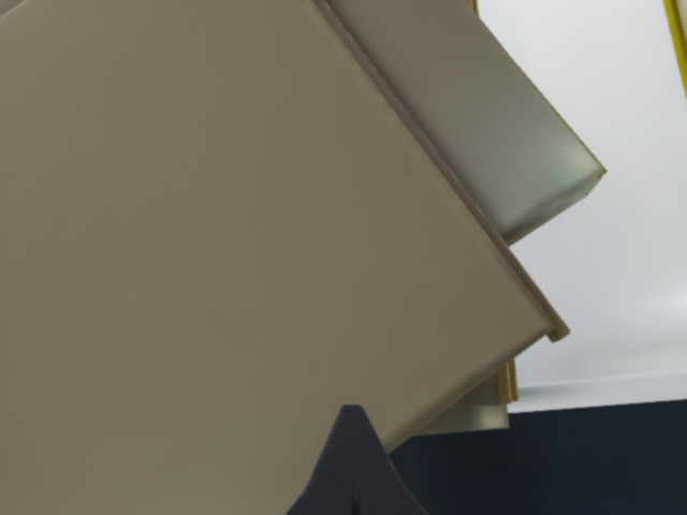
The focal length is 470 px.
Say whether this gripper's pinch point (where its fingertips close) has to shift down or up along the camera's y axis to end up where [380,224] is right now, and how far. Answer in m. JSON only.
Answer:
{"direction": "up", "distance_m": 0.056}

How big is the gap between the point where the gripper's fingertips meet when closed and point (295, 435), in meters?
0.138

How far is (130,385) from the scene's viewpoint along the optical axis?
9.53 inches

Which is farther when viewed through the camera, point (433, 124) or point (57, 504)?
point (433, 124)

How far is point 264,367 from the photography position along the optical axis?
240mm

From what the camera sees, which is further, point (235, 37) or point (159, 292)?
point (235, 37)

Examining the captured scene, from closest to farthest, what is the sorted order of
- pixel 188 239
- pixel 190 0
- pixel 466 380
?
1. pixel 466 380
2. pixel 188 239
3. pixel 190 0

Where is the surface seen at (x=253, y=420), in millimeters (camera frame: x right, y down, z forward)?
(-45, 82, 236)

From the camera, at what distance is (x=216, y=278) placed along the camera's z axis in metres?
0.249

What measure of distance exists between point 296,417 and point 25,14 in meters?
0.287

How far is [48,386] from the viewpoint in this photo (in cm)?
24.4

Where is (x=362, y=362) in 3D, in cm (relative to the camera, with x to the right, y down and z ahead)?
(0.9, 5.3, 23.7)

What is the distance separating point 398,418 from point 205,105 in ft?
0.654

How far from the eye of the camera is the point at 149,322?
24.7cm

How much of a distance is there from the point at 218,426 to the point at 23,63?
0.787 ft

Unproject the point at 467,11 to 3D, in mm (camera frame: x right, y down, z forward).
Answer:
(80, -159, 304)

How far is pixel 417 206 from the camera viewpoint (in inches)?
9.78

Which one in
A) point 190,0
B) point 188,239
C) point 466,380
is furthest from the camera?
point 190,0

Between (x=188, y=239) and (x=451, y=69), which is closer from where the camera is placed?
(x=188, y=239)

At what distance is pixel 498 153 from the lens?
0.949ft

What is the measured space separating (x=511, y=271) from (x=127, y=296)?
20.2 centimetres

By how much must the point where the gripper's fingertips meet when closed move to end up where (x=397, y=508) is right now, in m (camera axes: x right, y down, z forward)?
(0.006, -0.003, -0.042)

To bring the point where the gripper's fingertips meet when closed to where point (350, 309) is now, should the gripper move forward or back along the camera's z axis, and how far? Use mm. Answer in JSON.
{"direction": "forward", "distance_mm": 134}

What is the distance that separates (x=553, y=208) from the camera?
0.952 ft

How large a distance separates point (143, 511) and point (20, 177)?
0.192 metres

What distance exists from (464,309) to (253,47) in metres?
0.188

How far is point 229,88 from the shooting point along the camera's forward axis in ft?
0.878
